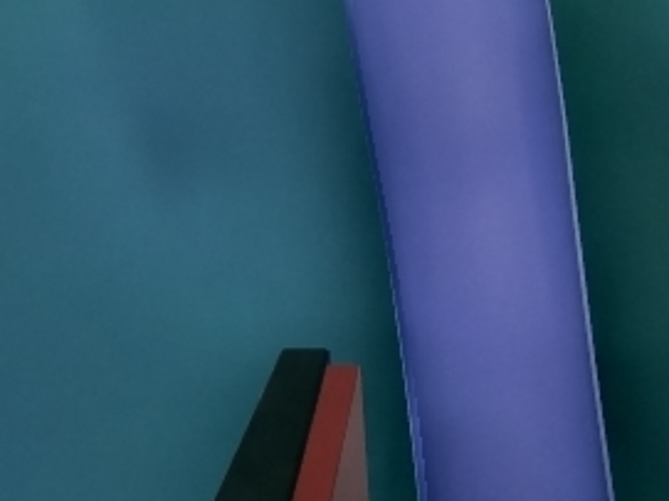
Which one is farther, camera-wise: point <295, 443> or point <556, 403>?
point <556, 403>

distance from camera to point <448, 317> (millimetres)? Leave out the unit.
121

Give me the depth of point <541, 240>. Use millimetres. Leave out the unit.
120

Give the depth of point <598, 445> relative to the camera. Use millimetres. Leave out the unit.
116

